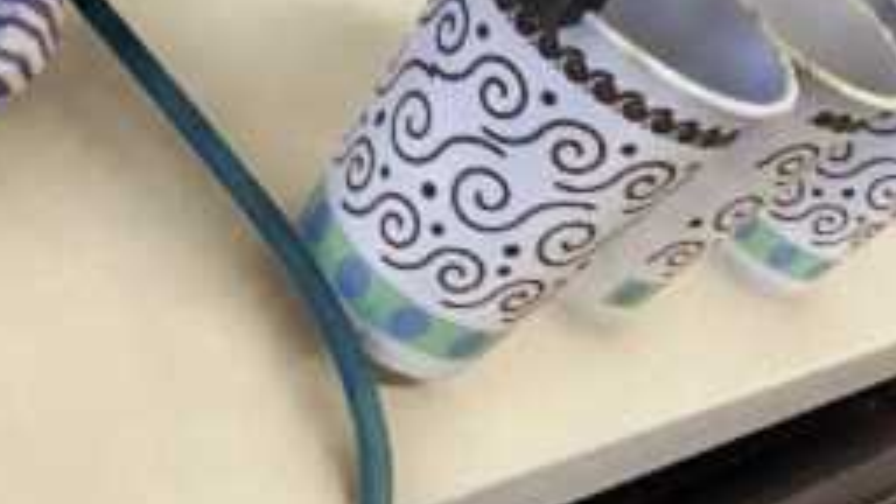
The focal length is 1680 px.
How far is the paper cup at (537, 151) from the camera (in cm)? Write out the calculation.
True size ≈ 7.2 cm
Opposite edges: (423, 10), (612, 244)
Size in the image = sqrt((612 - 423)^2 + (244 - 10)^2) = 301 px
Distance = focal length * true size / size in the image = 1680 * 7.2 / 301 = 40.2 cm
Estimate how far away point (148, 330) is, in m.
0.41
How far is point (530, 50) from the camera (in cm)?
37.2
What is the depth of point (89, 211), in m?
0.43
